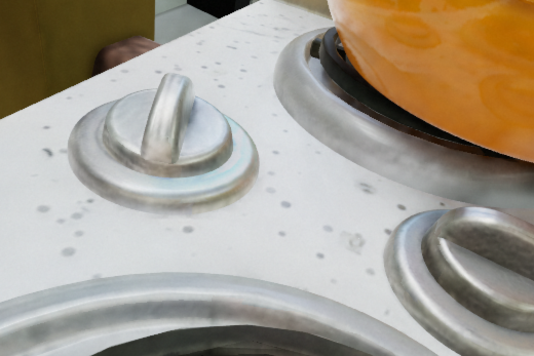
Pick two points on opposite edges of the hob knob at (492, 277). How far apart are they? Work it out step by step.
Physical size ≈ 2.5 cm
Opposite edges: (475, 313), (522, 219)
Size in pixels = √((522 - 475)² + (313 - 219)²) = 105 px
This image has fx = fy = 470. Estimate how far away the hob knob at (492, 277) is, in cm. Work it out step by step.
Distance = focal length × physical size / size in pixels = 470 × 2.5 / 105 = 11.2 cm
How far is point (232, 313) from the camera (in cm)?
8.7
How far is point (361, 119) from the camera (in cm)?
15.5
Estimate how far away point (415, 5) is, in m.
0.116
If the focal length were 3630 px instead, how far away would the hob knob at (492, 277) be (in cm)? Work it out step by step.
Distance = focal length × physical size / size in pixels = 3630 × 2.5 / 105 = 86.4 cm
